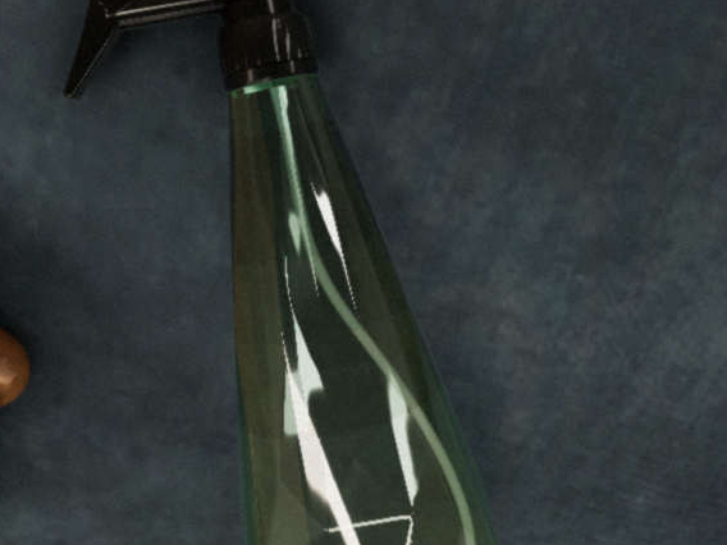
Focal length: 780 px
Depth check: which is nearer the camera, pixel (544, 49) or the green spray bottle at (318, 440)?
The green spray bottle at (318, 440) is closest.
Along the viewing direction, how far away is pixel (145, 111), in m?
0.276 m from the camera.
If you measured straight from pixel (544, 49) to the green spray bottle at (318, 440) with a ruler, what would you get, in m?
Just about 0.159 m.
